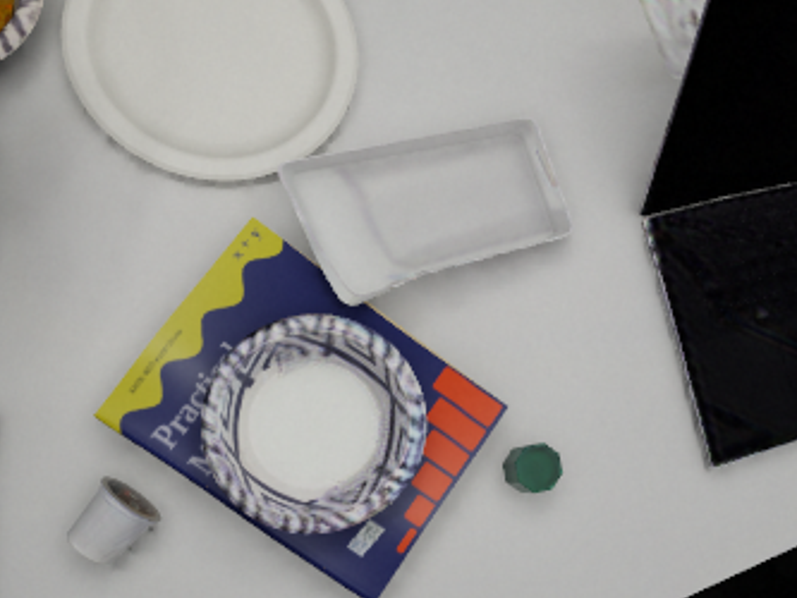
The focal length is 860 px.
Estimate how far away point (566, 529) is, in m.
0.72
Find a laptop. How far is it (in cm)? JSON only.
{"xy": [759, 348], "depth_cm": 78.1}
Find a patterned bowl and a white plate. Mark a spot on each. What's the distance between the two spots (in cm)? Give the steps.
Patterned bowl: pixel (283, 400), depth: about 63.0 cm
White plate: pixel (149, 27), depth: about 68.5 cm
Difference across the image: about 31.8 cm
Depth difference = 68.5 - 63.0 = 5.5 cm
Distance = sqrt(difference across the image^2 + depth difference^2) = sqrt(31.8^2 + 5.5^2) = 32.3 cm
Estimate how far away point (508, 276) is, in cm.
73.9
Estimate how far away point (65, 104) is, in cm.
66.2
